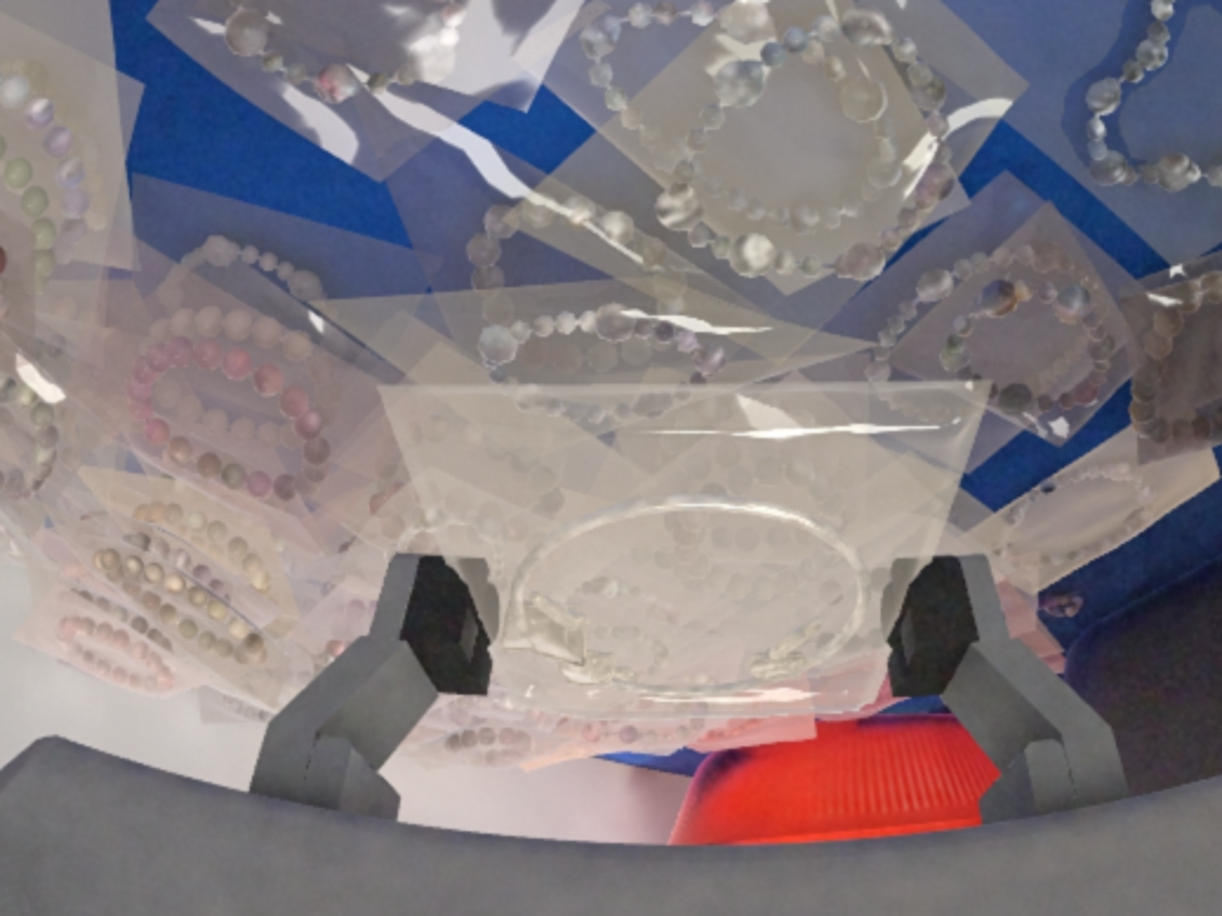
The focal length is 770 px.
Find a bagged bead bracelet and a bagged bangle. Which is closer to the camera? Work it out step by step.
Bagged bead bracelet: at (815, 90), depth ≈ 12.8 cm
Bagged bangle: at (792, 498), depth ≈ 9.5 cm
Depths: 9.5 < 12.8
Closer to the camera: bagged bangle
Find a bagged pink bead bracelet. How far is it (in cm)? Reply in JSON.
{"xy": [238, 429], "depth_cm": 18.0}
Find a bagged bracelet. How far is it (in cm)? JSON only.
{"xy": [1025, 300], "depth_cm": 16.0}
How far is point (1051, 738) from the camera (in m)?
0.089
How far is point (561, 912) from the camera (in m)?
0.065
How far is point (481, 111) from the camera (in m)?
0.152
